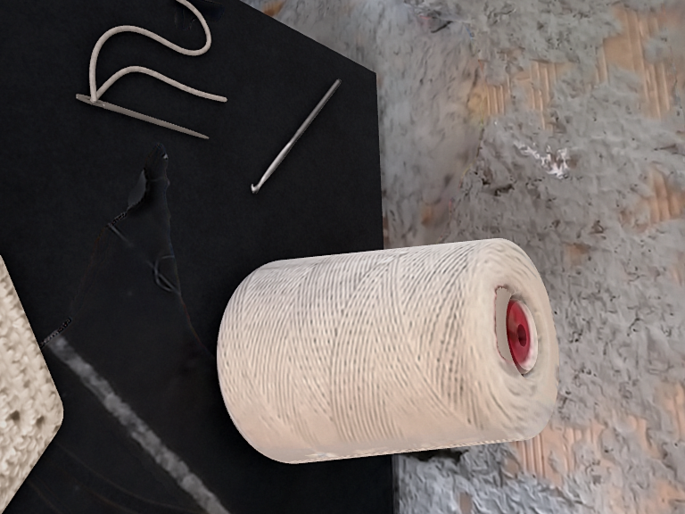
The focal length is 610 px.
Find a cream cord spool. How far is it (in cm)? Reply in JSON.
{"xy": [345, 334], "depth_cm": 29.6}
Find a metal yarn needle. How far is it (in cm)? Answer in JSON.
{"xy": [152, 120], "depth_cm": 35.3}
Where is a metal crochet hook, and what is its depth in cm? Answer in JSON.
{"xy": [278, 159], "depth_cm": 42.7}
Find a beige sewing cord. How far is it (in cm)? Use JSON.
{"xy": [194, 10], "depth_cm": 39.1}
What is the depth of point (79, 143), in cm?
31.9
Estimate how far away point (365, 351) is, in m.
0.288
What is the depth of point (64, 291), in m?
0.301
